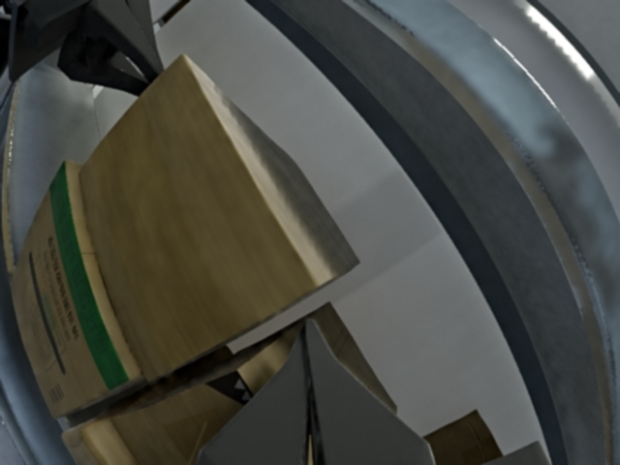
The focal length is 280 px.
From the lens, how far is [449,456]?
0.641ft

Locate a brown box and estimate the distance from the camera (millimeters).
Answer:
[183,232], 101 millimeters

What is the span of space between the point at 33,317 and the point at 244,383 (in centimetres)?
19.1

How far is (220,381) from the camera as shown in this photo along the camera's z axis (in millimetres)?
104

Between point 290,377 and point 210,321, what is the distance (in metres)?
0.044

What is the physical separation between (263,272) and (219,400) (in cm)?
6.7

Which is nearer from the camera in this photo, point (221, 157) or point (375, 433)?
point (375, 433)

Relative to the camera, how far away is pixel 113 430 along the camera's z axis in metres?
0.124

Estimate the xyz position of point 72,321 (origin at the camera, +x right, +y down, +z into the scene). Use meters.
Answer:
(-0.138, 0.051, 0.112)

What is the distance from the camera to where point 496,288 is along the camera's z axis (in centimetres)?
23.2

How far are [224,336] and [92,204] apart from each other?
0.108 meters

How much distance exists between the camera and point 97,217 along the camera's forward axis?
118mm

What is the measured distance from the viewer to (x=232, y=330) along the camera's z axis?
93 mm

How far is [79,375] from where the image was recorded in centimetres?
11.0

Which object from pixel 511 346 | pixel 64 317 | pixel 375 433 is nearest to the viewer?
pixel 375 433

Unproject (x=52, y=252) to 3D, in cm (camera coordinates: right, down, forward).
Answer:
(-16.4, 1.3, 12.1)

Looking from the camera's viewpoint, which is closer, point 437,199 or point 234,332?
point 234,332

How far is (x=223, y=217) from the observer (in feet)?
0.317
